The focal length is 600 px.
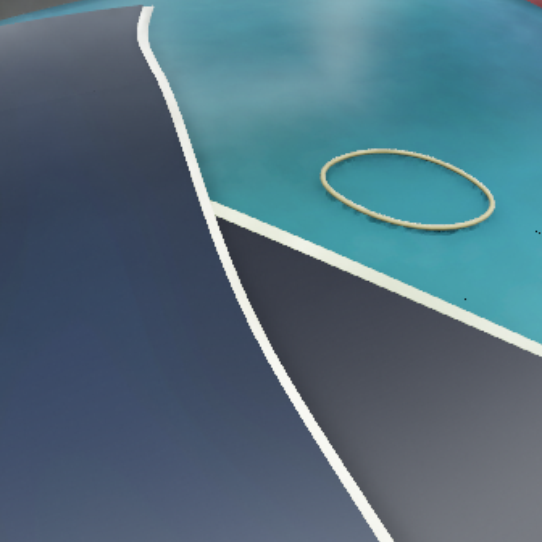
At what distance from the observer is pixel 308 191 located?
0.593ft

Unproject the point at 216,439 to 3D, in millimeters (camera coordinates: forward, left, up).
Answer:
(114, 11, -33)

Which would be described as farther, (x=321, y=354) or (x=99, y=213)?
(x=99, y=213)

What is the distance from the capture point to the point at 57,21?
0.281 m

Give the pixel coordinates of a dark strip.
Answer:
[108,455]

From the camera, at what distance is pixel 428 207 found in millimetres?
176

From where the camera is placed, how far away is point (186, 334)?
133mm

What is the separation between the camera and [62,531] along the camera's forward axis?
3.93 inches

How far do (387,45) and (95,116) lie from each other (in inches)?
5.55

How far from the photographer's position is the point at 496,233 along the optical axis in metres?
0.168

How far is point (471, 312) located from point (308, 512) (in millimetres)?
71

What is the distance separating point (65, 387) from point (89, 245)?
4.5 centimetres

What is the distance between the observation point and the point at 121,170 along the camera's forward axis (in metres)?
0.179

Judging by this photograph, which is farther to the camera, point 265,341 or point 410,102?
point 410,102

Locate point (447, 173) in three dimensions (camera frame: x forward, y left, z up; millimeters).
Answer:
(189, -58, 33)

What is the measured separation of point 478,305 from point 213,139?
0.348ft

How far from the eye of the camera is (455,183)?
0.185 meters
